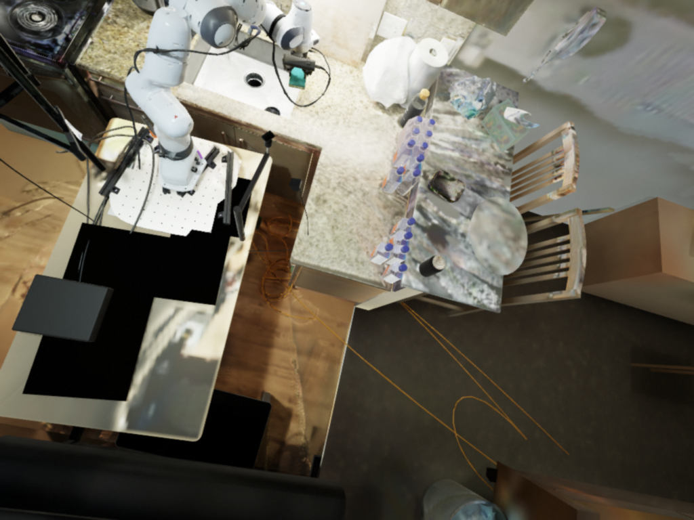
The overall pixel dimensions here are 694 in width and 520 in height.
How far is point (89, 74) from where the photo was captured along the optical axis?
1491 mm

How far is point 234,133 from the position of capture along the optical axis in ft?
5.535

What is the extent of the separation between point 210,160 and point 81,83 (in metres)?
0.699

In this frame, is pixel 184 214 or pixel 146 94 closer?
pixel 146 94

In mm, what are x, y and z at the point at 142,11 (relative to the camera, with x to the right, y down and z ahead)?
(-944, -1148, 1537)

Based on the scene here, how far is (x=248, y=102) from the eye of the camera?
1720 mm

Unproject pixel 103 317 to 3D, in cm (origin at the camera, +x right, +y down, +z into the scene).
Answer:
(-90.8, 21.3, 123.9)

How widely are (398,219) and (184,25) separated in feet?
3.489

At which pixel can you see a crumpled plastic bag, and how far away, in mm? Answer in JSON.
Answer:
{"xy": [472, 95], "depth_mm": 1564}

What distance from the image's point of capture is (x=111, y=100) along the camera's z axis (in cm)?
159.4

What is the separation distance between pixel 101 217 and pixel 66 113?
2.629 feet

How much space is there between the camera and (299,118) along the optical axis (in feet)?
5.223

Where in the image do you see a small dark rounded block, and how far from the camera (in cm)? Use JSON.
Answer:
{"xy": [449, 183], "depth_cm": 147.5}

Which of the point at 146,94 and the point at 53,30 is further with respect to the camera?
the point at 53,30

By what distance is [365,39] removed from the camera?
1607 mm

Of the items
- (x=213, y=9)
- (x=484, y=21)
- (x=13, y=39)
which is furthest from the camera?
(x=13, y=39)

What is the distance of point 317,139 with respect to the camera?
5.206ft

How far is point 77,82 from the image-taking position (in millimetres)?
1465

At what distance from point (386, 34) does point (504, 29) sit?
64.3 cm
